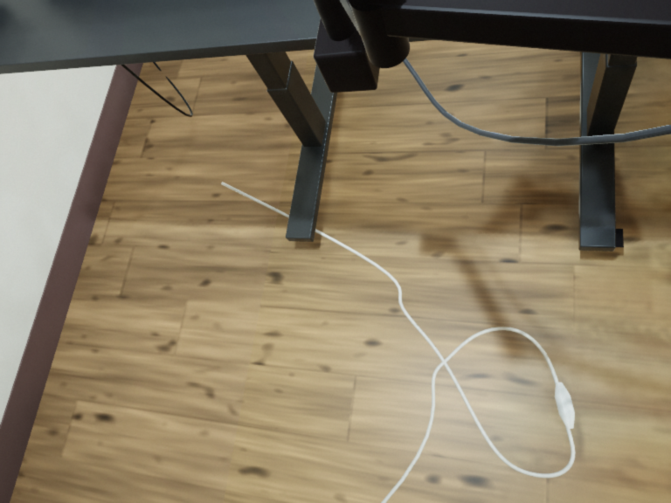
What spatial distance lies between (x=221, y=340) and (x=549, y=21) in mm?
1266

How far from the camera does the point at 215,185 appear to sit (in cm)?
159.3

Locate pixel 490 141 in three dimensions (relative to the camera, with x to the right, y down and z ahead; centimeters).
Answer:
(40.4, -28.6, 138.3)

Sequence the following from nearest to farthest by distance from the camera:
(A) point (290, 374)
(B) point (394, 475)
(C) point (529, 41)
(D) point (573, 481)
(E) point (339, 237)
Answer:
1. (C) point (529, 41)
2. (D) point (573, 481)
3. (B) point (394, 475)
4. (A) point (290, 374)
5. (E) point (339, 237)

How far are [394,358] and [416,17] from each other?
1.05 m

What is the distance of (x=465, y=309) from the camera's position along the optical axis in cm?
125.5

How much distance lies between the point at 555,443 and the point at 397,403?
0.34m

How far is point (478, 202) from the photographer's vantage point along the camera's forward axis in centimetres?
133.7

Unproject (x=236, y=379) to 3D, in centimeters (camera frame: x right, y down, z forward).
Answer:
(-25.4, 32.8, 136.0)

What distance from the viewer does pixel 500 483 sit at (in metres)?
1.11

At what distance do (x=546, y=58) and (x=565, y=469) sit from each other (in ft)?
3.35

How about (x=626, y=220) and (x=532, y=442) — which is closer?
(x=532, y=442)

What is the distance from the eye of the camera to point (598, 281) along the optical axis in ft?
3.91

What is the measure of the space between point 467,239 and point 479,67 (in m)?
0.51

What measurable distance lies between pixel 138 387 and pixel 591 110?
1.31 m

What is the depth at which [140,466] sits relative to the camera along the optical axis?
1.35 meters

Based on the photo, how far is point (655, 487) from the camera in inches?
40.65

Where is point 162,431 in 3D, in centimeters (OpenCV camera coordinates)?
(-44.8, 46.6, 137.0)

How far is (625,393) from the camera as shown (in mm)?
1102

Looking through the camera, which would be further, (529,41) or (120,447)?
(120,447)

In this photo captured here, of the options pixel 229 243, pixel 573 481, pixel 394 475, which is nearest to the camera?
pixel 573 481

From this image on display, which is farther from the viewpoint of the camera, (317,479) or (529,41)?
(317,479)

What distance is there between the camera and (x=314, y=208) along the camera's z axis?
1.36 metres
